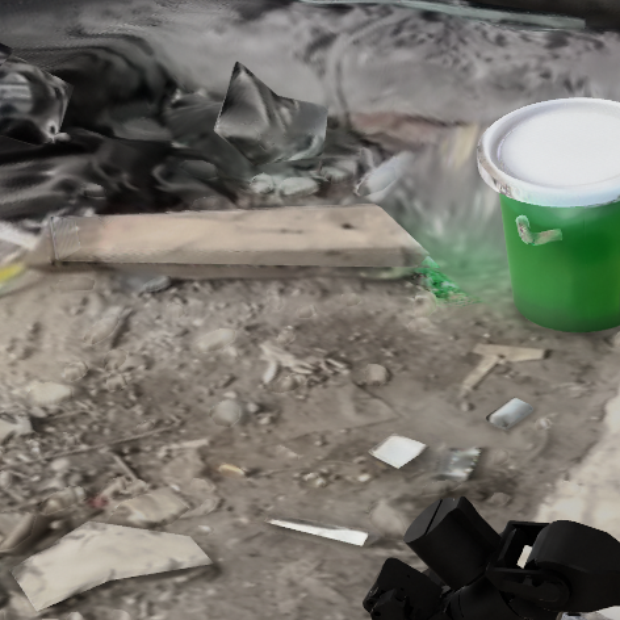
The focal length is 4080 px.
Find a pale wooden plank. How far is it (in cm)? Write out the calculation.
Pixel: (275, 237)
Opposite edges: (51, 229), (410, 236)
Size in the image = √((410 - 51)² + (236 - 229)²) = 359 px
Real size ≈ 43.8 cm
Depth = focal length × real size / size in the image = 4080 × 43.8 / 359 = 497.8 cm
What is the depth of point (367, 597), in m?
3.601
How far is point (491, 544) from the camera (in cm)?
353.2
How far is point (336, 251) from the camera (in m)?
4.878
